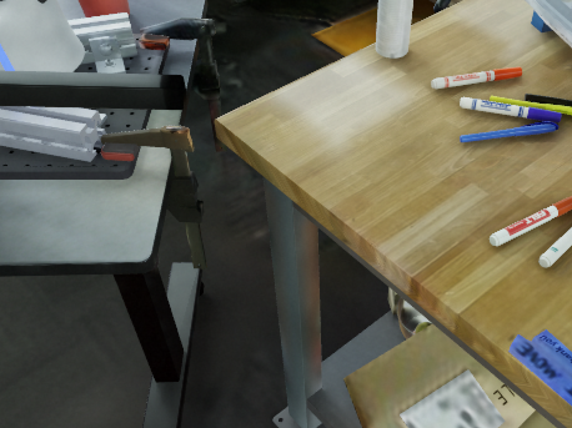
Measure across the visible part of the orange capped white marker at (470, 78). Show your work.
Actual size ≈ 9.5 cm
Endpoints: (431, 84), (494, 75)
Apparent size = √((494 - 431)² + (84 - 75)²) = 64 px
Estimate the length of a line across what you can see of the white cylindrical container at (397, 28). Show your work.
Actual size ≈ 4.9 cm
Endpoints: (377, 27), (410, 29)
Apparent size = √((410 - 377)² + (29 - 27)²) = 33 px
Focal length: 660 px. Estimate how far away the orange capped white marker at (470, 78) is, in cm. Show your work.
Distance = focal length · actual size / apparent size = 660 · 9.5 / 64 = 98.0 cm
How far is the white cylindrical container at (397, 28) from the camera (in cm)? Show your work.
Distance = focal length · actual size / apparent size = 660 · 4.9 / 33 = 98.0 cm
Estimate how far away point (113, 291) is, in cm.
161.8
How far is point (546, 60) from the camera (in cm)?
99.4
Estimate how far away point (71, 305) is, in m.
1.586
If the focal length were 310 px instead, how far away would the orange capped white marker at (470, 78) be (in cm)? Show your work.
Distance = focal length · actual size / apparent size = 310 · 9.5 / 64 = 46.0 cm
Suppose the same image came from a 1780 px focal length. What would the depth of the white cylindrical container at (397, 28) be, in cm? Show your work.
Distance = focal length · actual size / apparent size = 1780 · 4.9 / 33 = 264.3 cm
